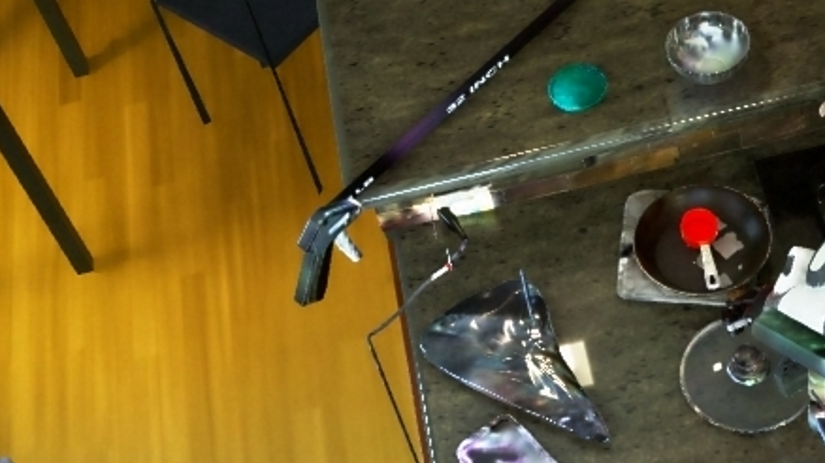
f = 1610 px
[INFO] range the steel mixing bowl at 690,49 to the shiny crumpled bag at 507,349: 0.53 m
[INFO] depth of the steel mixing bowl at 690,49: 2.42 m
[INFO] estimated width of the steel mixing bowl at 690,49: 0.12 m
